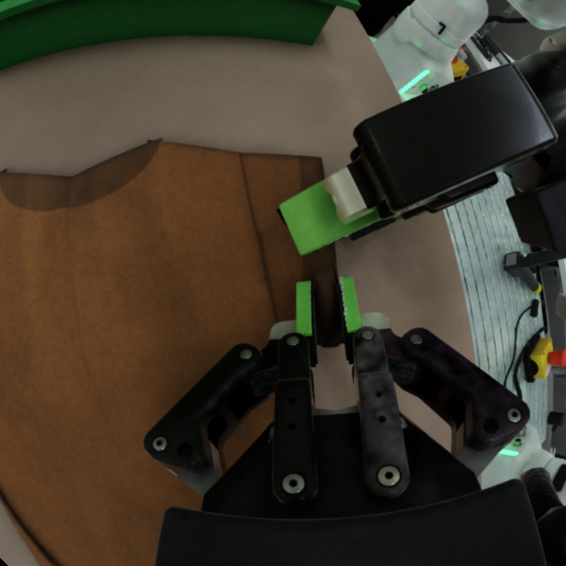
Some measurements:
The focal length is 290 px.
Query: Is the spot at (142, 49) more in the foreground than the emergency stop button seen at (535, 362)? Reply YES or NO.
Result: YES
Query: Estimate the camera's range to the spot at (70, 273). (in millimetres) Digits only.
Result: 146
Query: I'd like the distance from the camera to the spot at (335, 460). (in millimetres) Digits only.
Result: 74
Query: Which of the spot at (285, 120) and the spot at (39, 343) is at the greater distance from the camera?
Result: spot at (285, 120)
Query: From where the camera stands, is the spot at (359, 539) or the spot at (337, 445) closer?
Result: spot at (359, 539)
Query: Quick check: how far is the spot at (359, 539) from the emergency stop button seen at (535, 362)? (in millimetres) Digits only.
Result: 702
